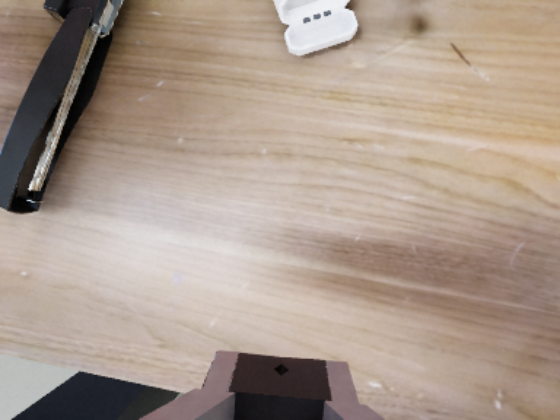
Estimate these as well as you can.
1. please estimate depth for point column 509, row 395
That's 10.7 in.
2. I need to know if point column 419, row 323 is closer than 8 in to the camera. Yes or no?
no
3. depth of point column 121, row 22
Around 11.4 in.
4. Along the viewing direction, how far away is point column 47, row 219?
Approximately 11.4 in.
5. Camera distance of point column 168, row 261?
Point column 168, row 261 sits about 11.2 in away.
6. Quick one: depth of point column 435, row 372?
Close to 10.8 in.
